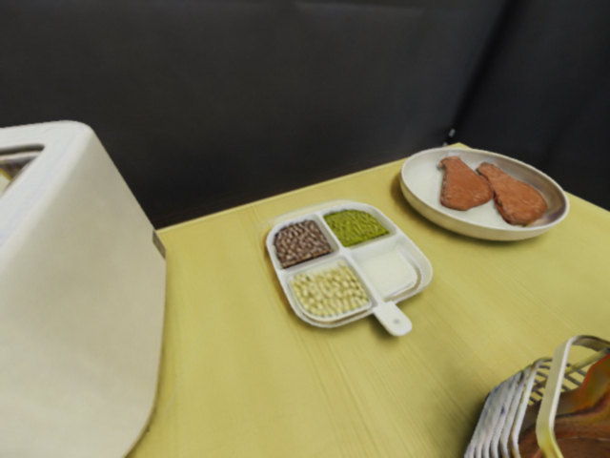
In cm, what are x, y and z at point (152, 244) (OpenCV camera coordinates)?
(-15.6, 1.6, 25.8)

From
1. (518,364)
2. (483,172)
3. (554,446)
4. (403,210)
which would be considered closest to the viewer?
(554,446)

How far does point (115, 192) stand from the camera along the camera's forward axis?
8.25 inches

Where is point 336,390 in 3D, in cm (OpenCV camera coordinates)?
(2.5, 12.9, 20.1)

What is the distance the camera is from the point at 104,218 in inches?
7.10

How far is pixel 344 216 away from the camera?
337 mm

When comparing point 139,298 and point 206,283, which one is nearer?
point 139,298

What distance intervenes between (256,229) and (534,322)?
31.2cm

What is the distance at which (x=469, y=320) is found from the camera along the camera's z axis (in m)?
0.241

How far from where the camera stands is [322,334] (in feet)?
0.769

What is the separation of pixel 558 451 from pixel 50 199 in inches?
10.09

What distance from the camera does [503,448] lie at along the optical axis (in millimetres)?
126

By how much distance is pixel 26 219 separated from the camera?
119mm

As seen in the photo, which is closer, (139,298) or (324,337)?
(139,298)

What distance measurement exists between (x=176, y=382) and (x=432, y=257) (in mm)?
287

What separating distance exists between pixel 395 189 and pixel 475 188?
0.359 ft

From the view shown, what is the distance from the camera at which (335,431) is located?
0.182 meters
